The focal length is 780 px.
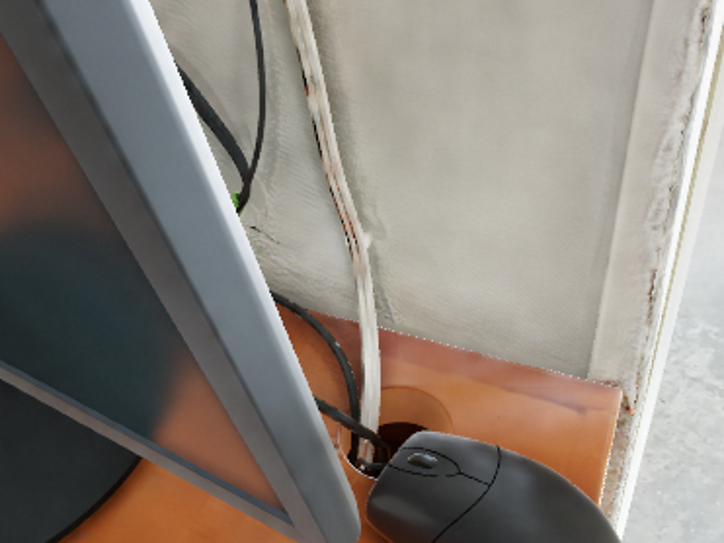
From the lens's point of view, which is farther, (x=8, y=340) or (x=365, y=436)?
(x=365, y=436)

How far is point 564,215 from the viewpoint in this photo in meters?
0.34

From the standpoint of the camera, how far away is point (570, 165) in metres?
0.33

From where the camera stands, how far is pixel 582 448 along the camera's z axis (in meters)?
0.37

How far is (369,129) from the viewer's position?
14.05 inches

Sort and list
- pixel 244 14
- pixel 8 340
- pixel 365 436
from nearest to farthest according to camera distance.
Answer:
pixel 8 340 → pixel 244 14 → pixel 365 436

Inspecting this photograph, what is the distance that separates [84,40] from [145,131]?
0.064 ft

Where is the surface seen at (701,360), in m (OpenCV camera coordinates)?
(0.618, 0.161, 1.373)

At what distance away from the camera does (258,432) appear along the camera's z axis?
8.18 inches

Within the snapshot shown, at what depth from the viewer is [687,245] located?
0.43 m

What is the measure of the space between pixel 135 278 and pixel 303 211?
237 mm

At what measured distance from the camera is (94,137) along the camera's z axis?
0.13 meters

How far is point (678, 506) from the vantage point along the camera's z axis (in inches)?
46.14

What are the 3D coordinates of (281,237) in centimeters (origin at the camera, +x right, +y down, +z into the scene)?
(-4.2, -1.9, 42.9)

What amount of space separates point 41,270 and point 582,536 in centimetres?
21.9

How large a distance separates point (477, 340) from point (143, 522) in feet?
0.59

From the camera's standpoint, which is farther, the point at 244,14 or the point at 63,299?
the point at 244,14
